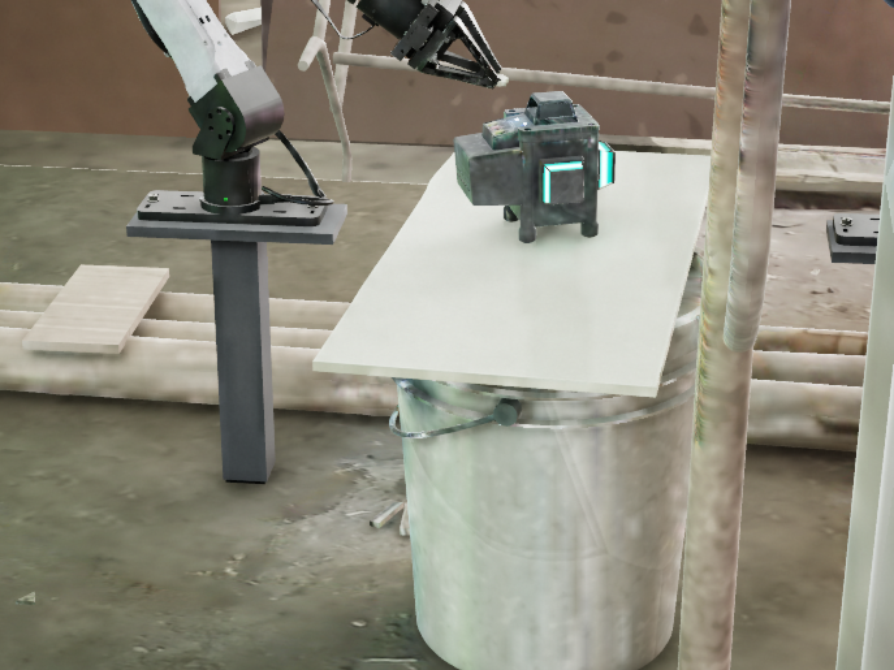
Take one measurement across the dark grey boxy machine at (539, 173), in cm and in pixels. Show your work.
Real span ≈ 12.3 cm
Edge pixels: (504, 112), (568, 223)
Span in the image = √((568 - 504)² + (223 - 112)²) = 128 px
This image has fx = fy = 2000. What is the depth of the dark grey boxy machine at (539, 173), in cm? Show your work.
Depth = focal length · real span / span in the image = 2000 · 12.3 / 128 = 192.2 cm
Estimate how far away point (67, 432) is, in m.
2.399
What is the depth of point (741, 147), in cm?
131.2
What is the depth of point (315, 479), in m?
2.282
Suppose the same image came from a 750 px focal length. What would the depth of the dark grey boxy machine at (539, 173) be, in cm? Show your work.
Depth = focal length · real span / span in the image = 750 · 12.3 / 128 = 72.1 cm
